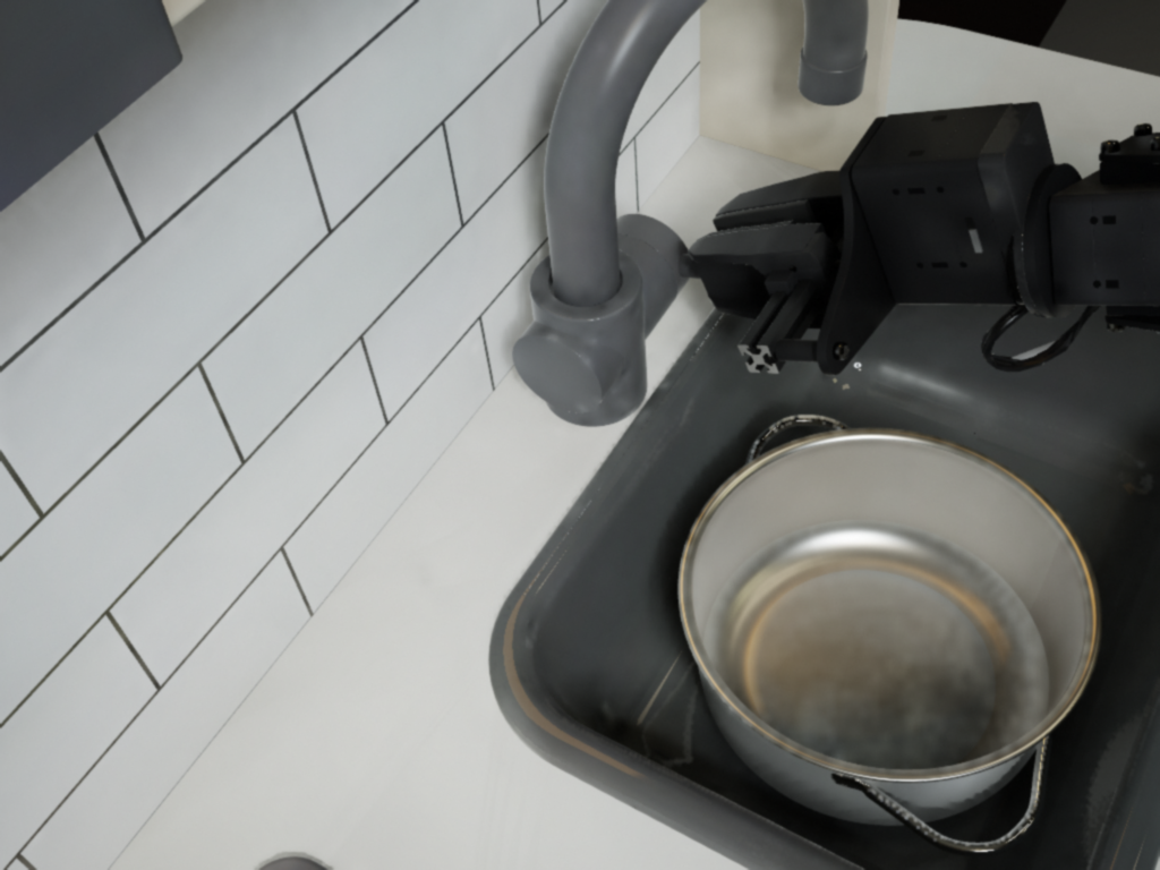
Edge to edge, how wide is the pot?
A) 5 cm
B) 8 cm
C) 12 cm
D) 3 cm
=> C) 12 cm
Okay, the tap spout at (591, 227) versus the pot: which one's closer to the camera?
A) the tap spout
B) the pot
=> A) the tap spout
